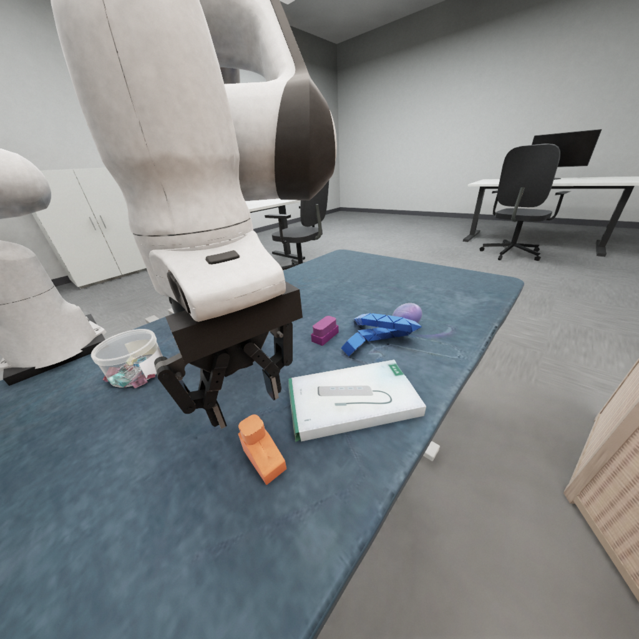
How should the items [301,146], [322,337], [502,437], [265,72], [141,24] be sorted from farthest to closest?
[502,437] > [322,337] > [265,72] > [301,146] > [141,24]

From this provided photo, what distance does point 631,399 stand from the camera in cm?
79.7

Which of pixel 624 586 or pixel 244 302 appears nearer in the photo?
pixel 244 302

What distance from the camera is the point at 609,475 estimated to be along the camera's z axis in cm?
78.5

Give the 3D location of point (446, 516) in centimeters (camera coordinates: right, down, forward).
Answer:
(44.2, 68.6, 92.0)

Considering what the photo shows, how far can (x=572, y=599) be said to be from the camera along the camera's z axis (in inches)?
28.83

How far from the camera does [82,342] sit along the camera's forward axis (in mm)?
595

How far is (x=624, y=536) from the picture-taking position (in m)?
0.744

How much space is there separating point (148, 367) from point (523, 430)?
4.823ft

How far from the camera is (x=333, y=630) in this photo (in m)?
0.712

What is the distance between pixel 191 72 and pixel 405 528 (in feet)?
3.899

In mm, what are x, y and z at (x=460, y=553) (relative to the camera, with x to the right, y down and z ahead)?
(444, 737, 833)

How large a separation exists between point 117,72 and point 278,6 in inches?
9.92

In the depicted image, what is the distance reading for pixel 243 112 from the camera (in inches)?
8.49

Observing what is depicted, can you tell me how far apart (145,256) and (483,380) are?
5.504ft

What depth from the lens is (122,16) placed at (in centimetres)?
12.6

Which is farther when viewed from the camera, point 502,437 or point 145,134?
point 502,437
